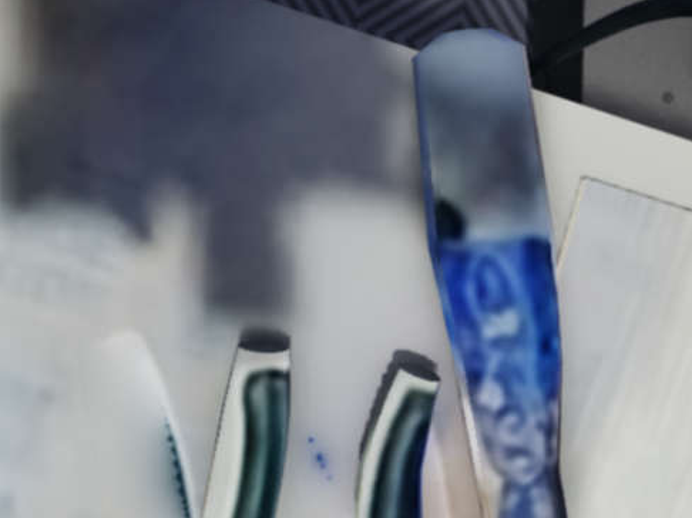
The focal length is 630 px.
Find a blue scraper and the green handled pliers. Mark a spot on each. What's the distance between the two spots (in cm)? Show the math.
Blue scraper: pixel (499, 340), depth ≈ 18.3 cm
Green handled pliers: pixel (242, 508), depth ≈ 18.6 cm
Offset in the image plane ≈ 9.0 cm
Depth offset = 18.6 - 18.3 = 0.3 cm
Straight-line distance = sqrt(offset in the image plane^2 + depth offset^2) = sqrt(9.0^2 + 0.3^2) = 9.0 cm
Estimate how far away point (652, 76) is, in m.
0.641
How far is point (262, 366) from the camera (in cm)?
18.3
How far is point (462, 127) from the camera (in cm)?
18.4
